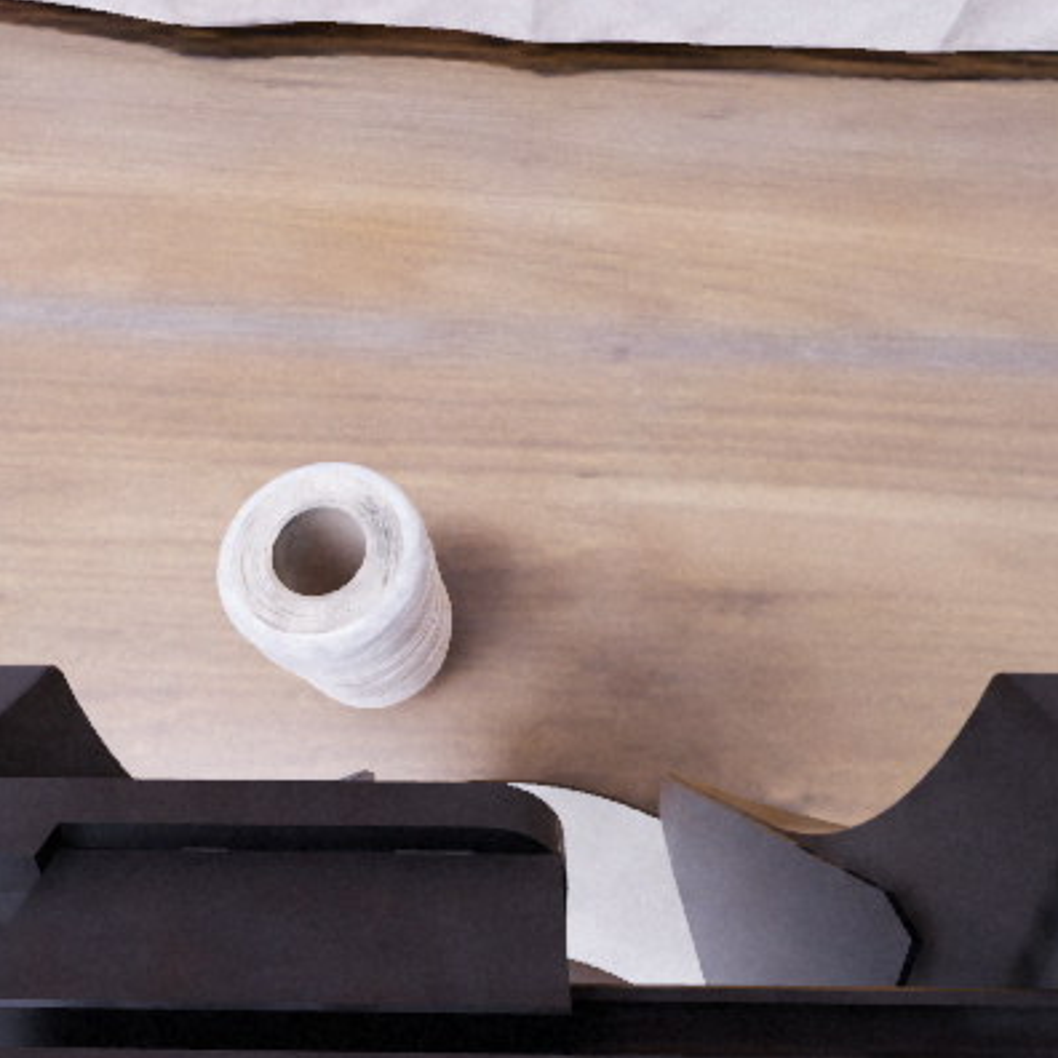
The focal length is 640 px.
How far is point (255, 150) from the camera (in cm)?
36.3
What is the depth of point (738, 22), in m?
0.37
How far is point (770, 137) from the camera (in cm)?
37.9
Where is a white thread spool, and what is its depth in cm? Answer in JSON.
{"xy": [354, 546], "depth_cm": 18.0}
